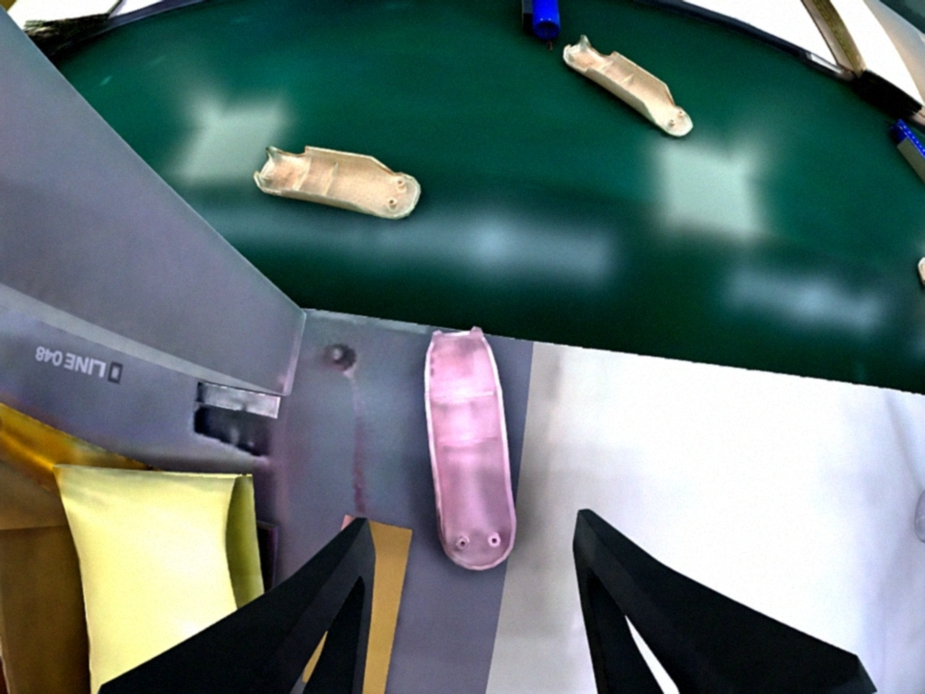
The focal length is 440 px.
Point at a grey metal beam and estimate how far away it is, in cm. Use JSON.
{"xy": [143, 253], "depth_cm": 8.3}
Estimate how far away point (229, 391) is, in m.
0.176
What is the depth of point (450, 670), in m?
0.150
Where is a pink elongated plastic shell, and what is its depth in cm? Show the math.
Pixel: (471, 444)
Edge pixels: (458, 332), (481, 570)
Apparent size = sqrt((481 - 458)^2 + (570 - 332)^2) = 239 px
True size ≈ 9.5 cm
Distance = focal length * true size / apparent size = 440 * 9.5 / 239 = 17.5 cm
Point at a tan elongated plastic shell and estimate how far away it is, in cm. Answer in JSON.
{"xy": [614, 67], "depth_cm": 23.4}
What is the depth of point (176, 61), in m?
0.256
